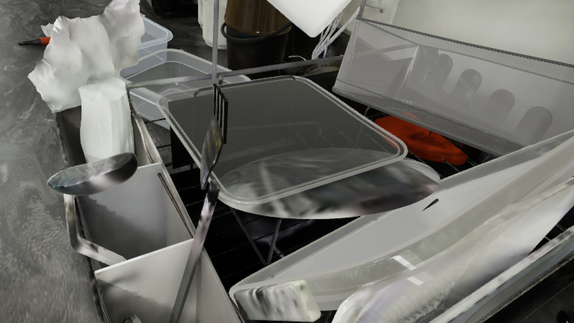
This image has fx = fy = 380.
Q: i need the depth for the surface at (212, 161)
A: 6.7 inches
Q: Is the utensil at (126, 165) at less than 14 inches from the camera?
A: Yes
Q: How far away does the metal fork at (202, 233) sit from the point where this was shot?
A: 8.4 inches
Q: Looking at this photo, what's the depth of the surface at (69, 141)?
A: 12.7 inches
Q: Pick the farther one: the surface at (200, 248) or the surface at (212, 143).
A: The surface at (200, 248)
